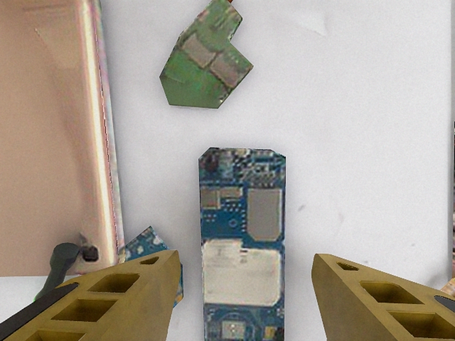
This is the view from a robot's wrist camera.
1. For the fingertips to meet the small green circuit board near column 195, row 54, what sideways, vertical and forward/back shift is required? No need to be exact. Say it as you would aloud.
Left by three centimetres, up by eight centimetres and forward by six centimetres
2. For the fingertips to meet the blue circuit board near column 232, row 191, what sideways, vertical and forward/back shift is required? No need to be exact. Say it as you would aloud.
Left by one centimetre, up by two centimetres and forward by three centimetres
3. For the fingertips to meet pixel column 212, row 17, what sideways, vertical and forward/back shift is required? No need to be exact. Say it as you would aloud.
Left by two centimetres, up by ten centimetres and forward by six centimetres
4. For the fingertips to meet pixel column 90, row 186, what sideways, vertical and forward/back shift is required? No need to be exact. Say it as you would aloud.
Left by eight centimetres, up by two centimetres and forward by three centimetres
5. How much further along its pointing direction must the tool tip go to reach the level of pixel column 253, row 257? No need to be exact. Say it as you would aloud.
Two centimetres
